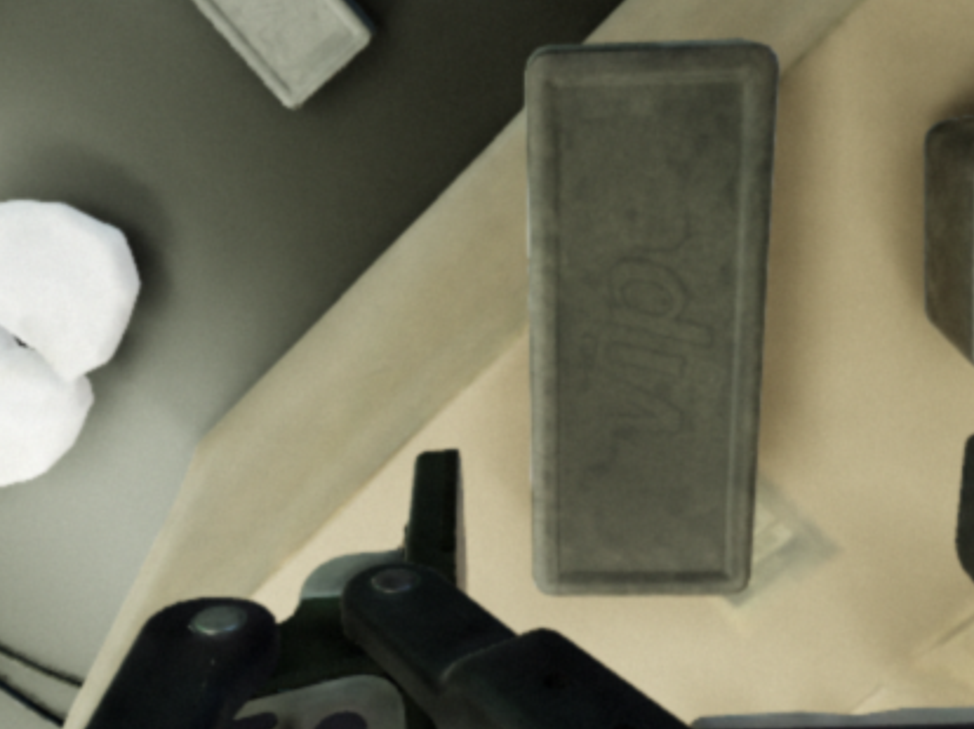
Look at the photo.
Does a 8 centimeters opening suffice to grasp the dark block seen at x=619, y=398 across its width? yes
The dark block seen at x=619, y=398 — how long is it, in centimetres? 12.4 centimeters
What depth would a depth sensor at the camera report for the dark block seen at x=619, y=398, in centimetres? 23.3 centimeters
